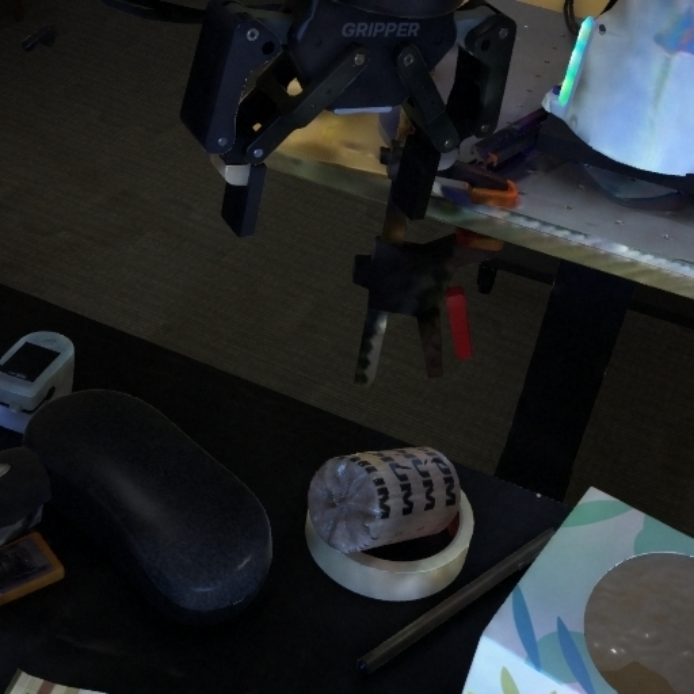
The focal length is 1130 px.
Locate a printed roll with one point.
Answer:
(354, 517)

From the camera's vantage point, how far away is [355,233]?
229.4 centimetres

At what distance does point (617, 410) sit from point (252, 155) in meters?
1.57

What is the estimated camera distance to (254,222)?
50.7 centimetres

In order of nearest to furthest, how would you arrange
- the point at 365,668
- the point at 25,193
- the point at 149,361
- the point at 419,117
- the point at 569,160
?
the point at 419,117, the point at 365,668, the point at 149,361, the point at 569,160, the point at 25,193

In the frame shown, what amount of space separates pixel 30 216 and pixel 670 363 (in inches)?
48.84

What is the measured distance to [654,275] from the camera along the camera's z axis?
889 millimetres

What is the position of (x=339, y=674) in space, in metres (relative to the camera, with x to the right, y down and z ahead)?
(-0.004, 0.166, 0.575)

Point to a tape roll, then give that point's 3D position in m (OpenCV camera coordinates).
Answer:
(359, 578), at (0.007, 0.124, 0.610)

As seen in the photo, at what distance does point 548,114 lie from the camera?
1005 mm

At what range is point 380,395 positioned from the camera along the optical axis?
74.82 inches

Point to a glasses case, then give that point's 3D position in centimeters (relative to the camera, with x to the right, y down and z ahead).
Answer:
[174, 510], at (-8.9, 8.4, 58.6)

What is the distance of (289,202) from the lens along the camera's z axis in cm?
235.6

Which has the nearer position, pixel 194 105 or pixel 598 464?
pixel 194 105

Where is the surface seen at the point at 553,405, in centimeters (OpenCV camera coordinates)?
(21.2, 6.0, 116.1)

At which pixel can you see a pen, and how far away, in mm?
(410, 633), 590 mm

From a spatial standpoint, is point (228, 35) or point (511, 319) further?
point (511, 319)

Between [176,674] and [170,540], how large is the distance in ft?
0.22

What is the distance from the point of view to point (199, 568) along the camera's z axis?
0.56 m

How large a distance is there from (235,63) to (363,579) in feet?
0.96

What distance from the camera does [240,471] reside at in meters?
0.68
